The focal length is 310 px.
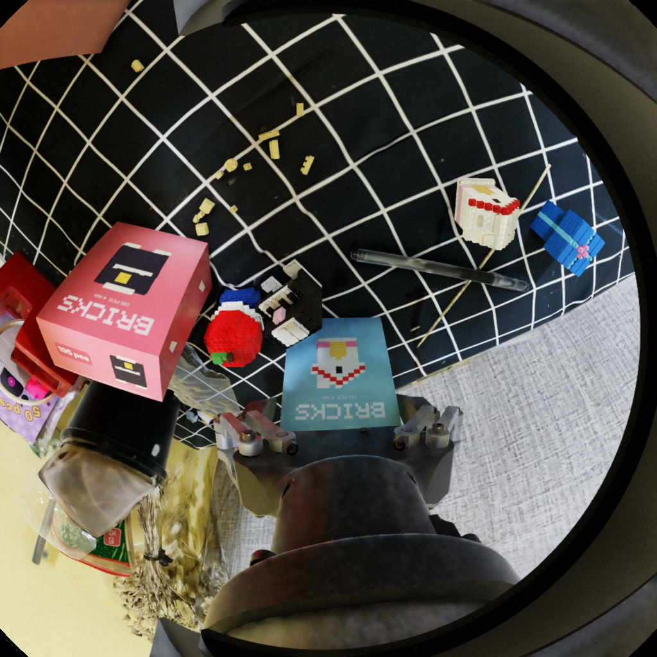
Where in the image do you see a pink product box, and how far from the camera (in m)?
(149,314), 0.141 m

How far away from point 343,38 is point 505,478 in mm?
338

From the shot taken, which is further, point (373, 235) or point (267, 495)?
point (373, 235)

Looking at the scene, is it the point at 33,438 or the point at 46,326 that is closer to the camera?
the point at 46,326

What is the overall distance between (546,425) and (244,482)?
0.26 meters

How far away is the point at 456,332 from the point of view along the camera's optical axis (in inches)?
10.82

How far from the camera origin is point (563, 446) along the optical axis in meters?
0.20

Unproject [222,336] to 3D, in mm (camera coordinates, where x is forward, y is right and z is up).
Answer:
(195, -70, -5)

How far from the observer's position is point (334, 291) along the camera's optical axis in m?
0.24

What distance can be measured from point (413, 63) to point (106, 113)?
192mm

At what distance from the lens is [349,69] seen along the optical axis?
0.417ft

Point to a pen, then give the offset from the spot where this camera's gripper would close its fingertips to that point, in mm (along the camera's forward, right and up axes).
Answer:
(491, 276), offset (-17, 123, 94)

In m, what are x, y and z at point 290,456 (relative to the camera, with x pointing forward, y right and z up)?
(0.114, -0.015, -0.051)

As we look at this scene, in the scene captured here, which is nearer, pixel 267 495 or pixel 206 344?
pixel 267 495

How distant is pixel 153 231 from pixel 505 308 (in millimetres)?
303

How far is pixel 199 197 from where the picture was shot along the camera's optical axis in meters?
0.18

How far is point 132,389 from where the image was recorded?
14.7 centimetres

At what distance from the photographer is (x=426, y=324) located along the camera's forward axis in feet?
0.87

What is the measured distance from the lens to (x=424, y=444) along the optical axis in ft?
0.39
